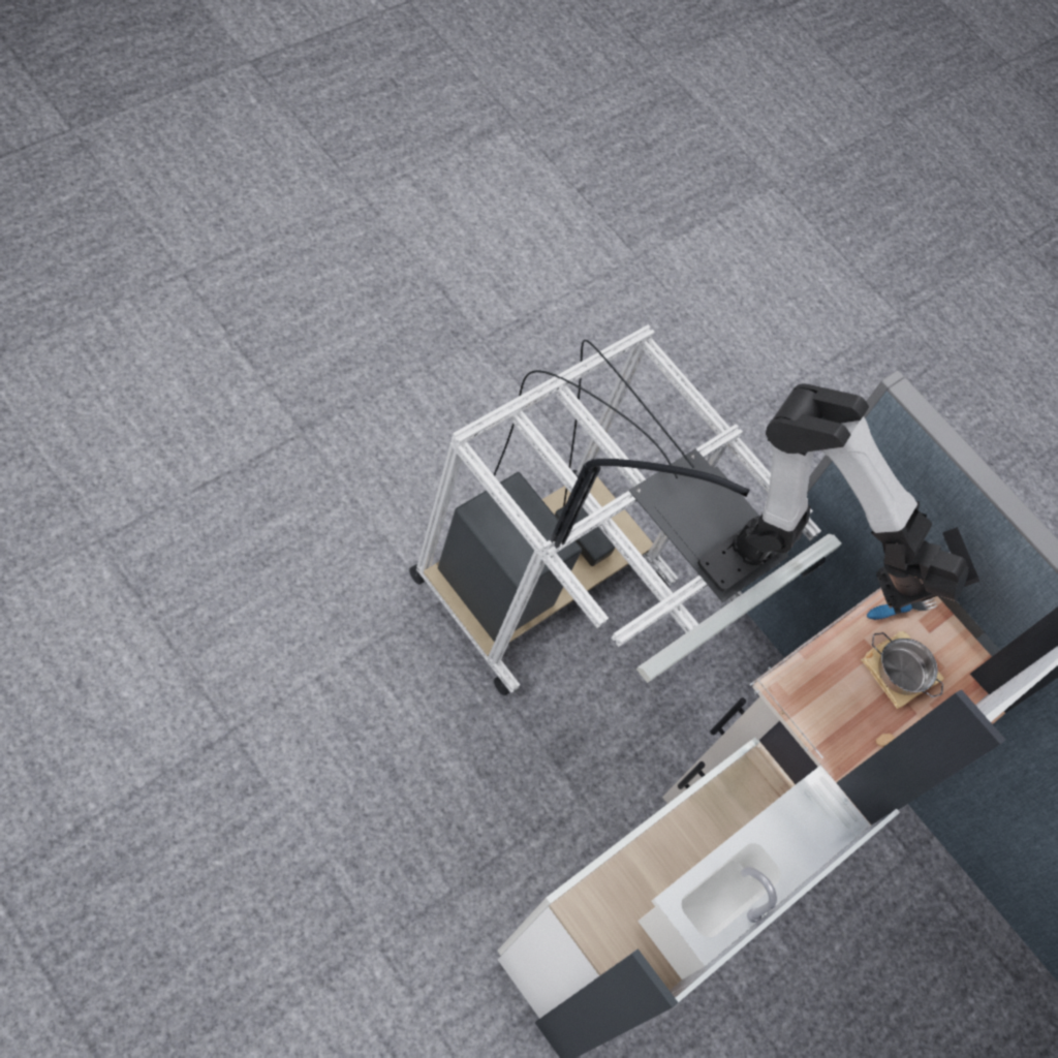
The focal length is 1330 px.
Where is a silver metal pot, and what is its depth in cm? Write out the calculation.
Location: (901, 656)
Opposite edges: (879, 671), (935, 657)
Size in the image = sqrt((935 - 879)^2 + (671 - 657)^2) = 58 px
Physical size ≈ 10.0 cm
Depth = focal length * physical size / size in the image = 1330 * 10.0 / 58 = 229.3 cm
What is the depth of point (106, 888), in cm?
243.6
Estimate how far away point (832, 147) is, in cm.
369.5
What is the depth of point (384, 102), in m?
3.45
